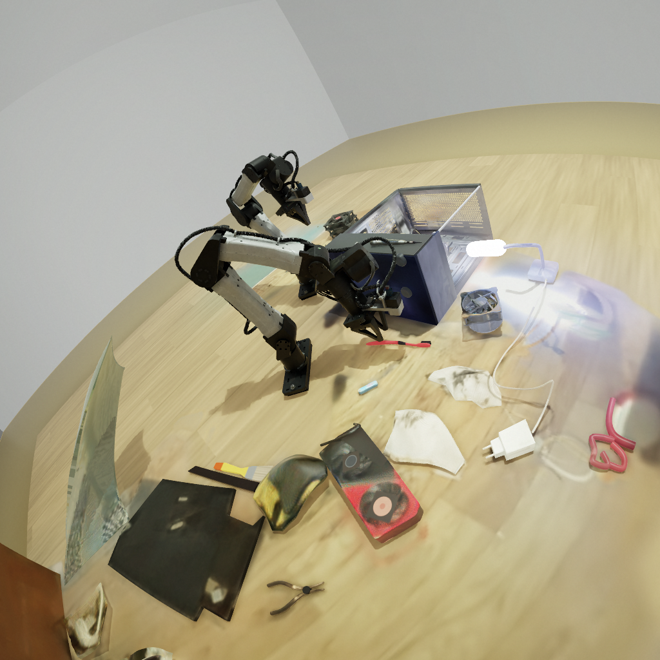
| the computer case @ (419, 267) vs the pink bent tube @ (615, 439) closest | The pink bent tube |
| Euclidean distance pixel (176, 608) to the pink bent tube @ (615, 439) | 92 centimetres |
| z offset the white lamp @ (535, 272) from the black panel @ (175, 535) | 12 centimetres |
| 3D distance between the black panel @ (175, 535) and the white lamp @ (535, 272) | 114 centimetres |
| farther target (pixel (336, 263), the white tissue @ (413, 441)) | Pixel (336, 263) |
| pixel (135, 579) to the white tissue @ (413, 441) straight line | 77 centimetres |
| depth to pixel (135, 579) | 57 centimetres |
